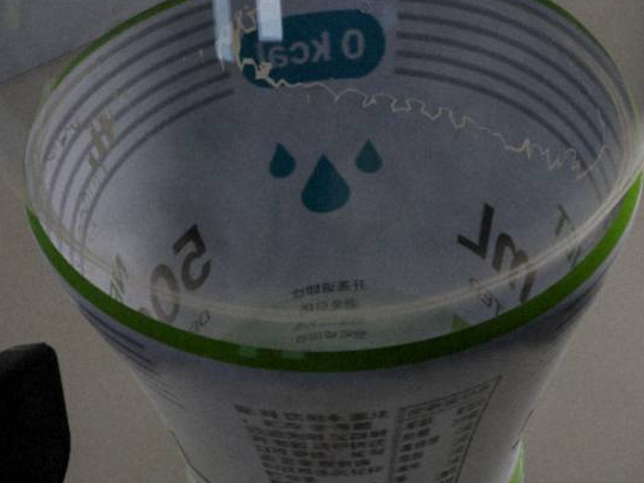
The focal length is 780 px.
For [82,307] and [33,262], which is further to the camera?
[33,262]

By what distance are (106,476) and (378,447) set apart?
0.499 ft

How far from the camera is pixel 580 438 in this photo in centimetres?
21.3

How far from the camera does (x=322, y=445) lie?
0.264ft

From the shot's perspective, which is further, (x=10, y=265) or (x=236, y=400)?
(x=10, y=265)

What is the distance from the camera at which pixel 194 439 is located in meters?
0.092

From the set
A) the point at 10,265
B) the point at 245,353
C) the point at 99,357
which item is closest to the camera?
the point at 245,353

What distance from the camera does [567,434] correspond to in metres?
0.214

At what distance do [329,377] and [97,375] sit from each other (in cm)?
18.5

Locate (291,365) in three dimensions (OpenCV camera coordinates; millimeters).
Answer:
(-3, 11, 67)

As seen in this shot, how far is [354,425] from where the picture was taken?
0.248 feet

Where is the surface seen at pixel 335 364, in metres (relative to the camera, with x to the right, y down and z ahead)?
(0.001, 0.011, 0.067)

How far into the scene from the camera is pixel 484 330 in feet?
0.224

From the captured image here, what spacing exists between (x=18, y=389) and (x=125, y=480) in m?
0.109

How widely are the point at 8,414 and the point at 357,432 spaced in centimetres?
5.7

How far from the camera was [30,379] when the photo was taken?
0.116 m

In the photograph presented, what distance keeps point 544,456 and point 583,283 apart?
152 mm

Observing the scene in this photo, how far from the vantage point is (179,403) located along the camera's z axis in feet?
0.269

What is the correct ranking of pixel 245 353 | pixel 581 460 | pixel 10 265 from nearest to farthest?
1. pixel 245 353
2. pixel 581 460
3. pixel 10 265

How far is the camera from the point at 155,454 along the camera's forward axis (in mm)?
217

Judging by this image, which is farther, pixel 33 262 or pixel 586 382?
pixel 33 262

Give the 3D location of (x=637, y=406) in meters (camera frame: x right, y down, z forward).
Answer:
(0.090, 0.047, 0.220)
